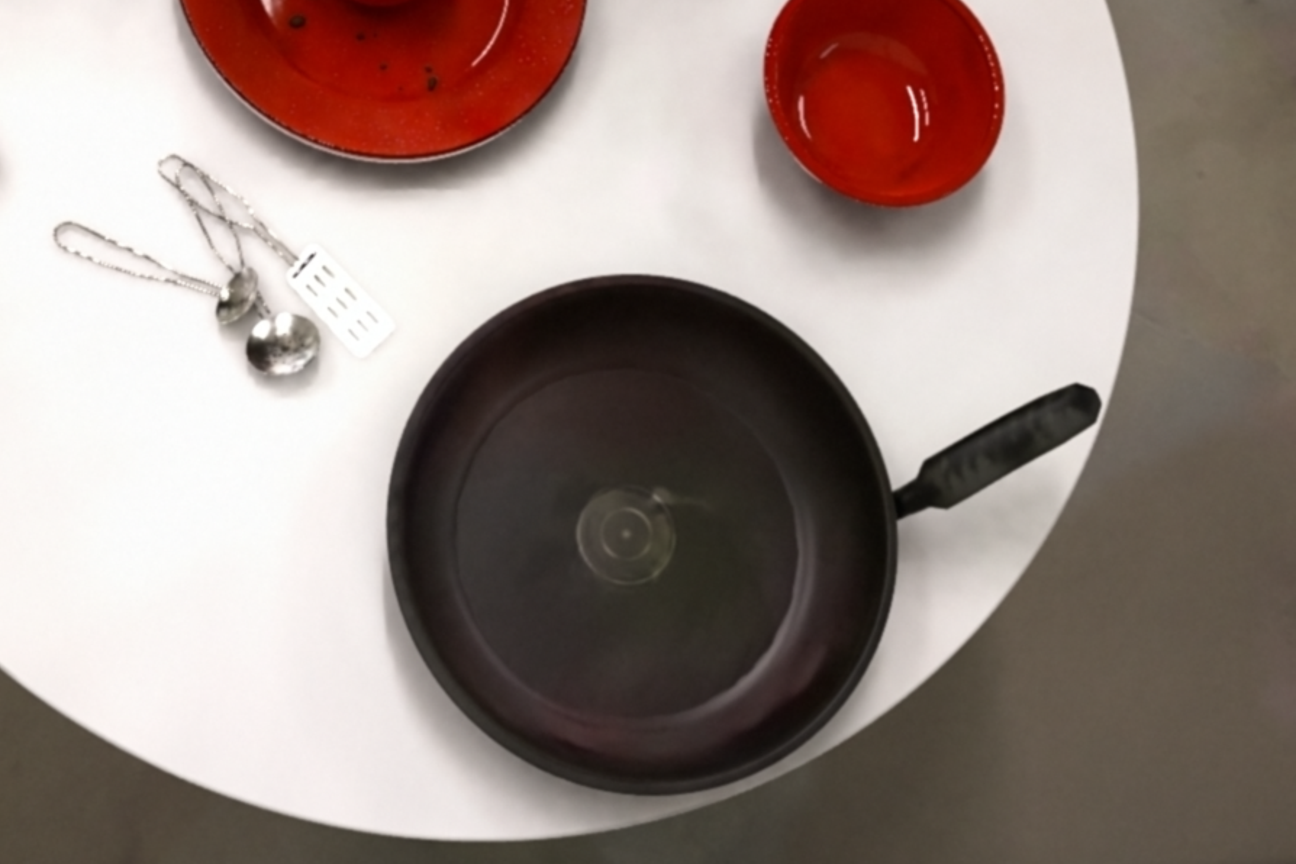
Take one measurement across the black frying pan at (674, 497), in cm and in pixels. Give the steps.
Actual span ≈ 30.3 cm
Edges: (652, 795), (777, 320)
Span in the image = √((777 − 652)² + (795 − 320)²) = 491 px
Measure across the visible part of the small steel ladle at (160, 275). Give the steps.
Actual span ≈ 11.7 cm
Edges: (72, 253), (254, 299)
Span in the image = √((254 − 72)² + (299 − 253)²) = 188 px
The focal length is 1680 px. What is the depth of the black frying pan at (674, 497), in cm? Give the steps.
Depth = focal length × actual span / span in the image = 1680 × 30.3 / 491 = 103.7 cm
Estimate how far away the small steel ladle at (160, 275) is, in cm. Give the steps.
Depth = focal length × actual span / span in the image = 1680 × 11.7 / 188 = 104.6 cm
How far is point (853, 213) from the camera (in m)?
1.127
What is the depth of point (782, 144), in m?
1.124
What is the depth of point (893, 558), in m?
1.034
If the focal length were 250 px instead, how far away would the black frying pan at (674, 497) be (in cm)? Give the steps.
Depth = focal length × actual span / span in the image = 250 × 30.3 / 491 = 15.4 cm
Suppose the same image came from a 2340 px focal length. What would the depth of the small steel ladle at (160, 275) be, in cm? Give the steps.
Depth = focal length × actual span / span in the image = 2340 × 11.7 / 188 = 145.6 cm
